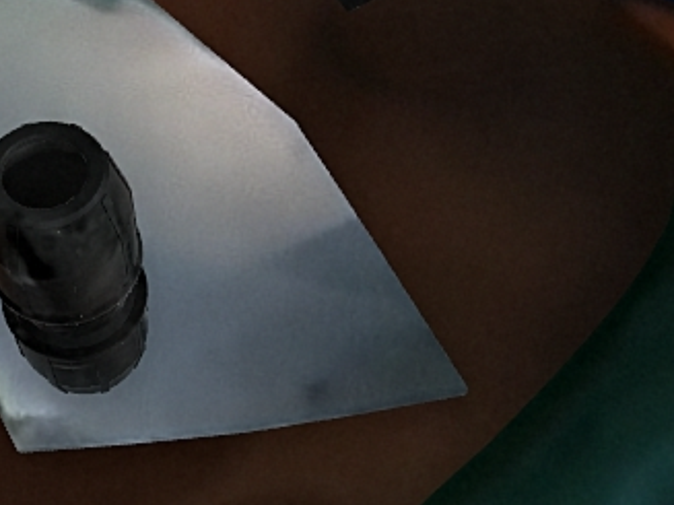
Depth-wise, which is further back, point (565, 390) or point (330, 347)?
point (330, 347)
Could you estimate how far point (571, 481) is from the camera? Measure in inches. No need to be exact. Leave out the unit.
11
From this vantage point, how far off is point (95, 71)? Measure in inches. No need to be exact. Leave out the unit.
18
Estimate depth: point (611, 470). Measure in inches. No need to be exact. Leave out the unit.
12
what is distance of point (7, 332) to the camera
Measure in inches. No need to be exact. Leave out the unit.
15
